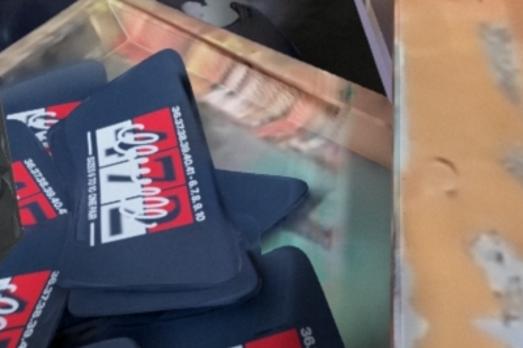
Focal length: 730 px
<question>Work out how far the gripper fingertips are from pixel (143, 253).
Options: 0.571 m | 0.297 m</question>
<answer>0.297 m</answer>
